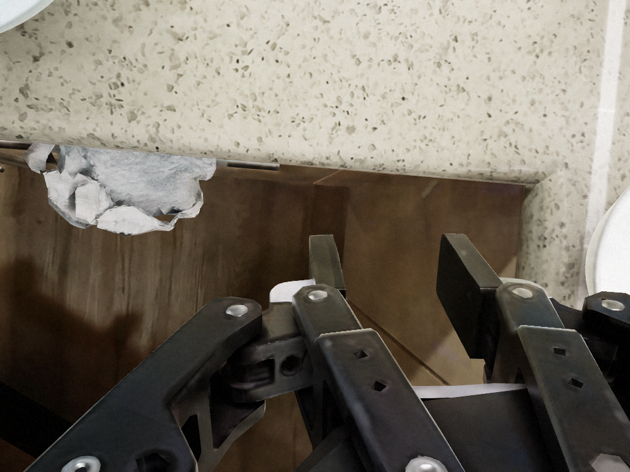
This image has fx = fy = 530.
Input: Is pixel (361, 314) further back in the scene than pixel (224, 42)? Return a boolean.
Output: true
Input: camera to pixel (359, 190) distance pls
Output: about 973 mm
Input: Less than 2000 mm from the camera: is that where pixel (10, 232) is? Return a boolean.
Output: true
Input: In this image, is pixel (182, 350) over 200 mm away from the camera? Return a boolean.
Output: false
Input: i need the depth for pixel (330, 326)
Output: about 110 mm
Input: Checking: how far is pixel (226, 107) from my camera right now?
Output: about 300 mm
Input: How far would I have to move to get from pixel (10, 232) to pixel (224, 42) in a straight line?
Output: about 986 mm
